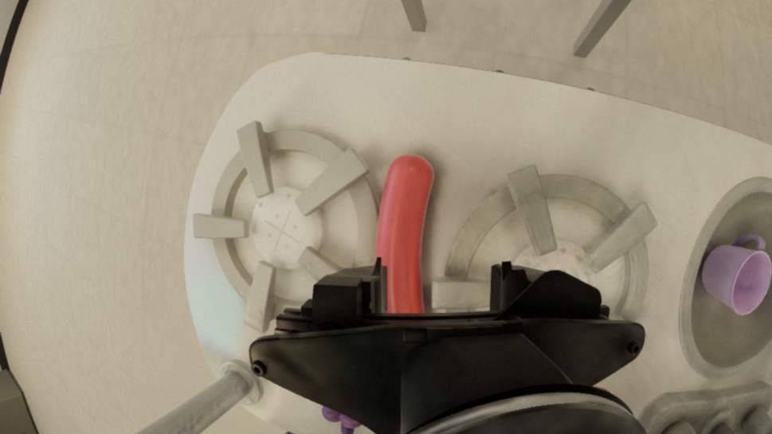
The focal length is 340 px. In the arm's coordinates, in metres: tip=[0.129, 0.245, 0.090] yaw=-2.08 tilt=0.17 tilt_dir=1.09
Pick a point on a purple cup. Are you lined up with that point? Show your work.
Purple cup: at (750, 283)
Where the gripper would land: (446, 263)
Offset right in the picture: about 0.267 m
Offset up in the picture: about -0.043 m
Picture right, in the arm's axes = (cos(yaw), sin(yaw)) = (cos(-2.08), sin(-2.08)) = (-0.487, -0.873)
Picture up, in the arm's axes = (-sin(yaw), cos(yaw)) = (0.873, -0.487)
Move = offset right * picture right + offset up * picture up = 0.267 * (-0.487, -0.873) + (-0.043) * (0.873, -0.487) = (-0.168, -0.212) m
Target = tip + move = (0.129, 0.245) + (-0.168, -0.212) = (-0.039, 0.033) m
Distance to move = sqrt((-0.168)^2 + (-0.212)^2) = 0.270 m
Lined up (within 0.02 m)? 0.270 >= 0.02, so no
